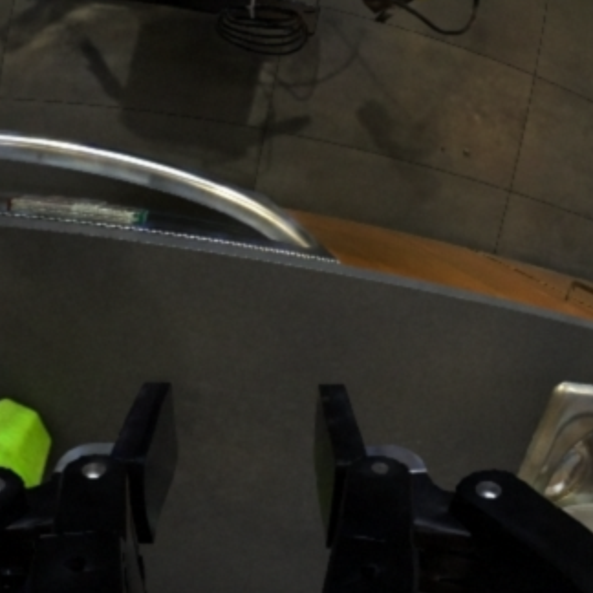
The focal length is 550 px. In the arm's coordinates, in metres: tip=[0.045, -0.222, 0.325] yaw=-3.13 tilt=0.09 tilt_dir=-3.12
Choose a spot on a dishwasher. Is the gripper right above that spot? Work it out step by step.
Dishwasher: at (273, 226)
Going straight down, the gripper lands at: (225, 240)
Gap right in the picture ≈ 0.038 m
Gap up in the picture ≈ 0.006 m
Picture right, in the arm's axes = (cos(yaw), sin(yaw)) = (cos(-3.13), sin(-3.13)) = (-1.000, -0.012)
Picture up, in the arm's axes = (-sin(yaw), cos(yaw)) = (0.012, -1.000)
Move = gap right · picture right + gap up · picture up = 0.038 · (-1.000, -0.012) + 0.006 · (0.012, -1.000) = (-0.038, -0.006) m
Target = tip + move = (0.045, -0.222) + (-0.038, -0.006) = (0.007, -0.228) m
Distance to move = √((-0.038)² + (-0.006)²) = 0.038 m
Lined up (within 0.02 m)? 0.038 ≥ 0.02, so no
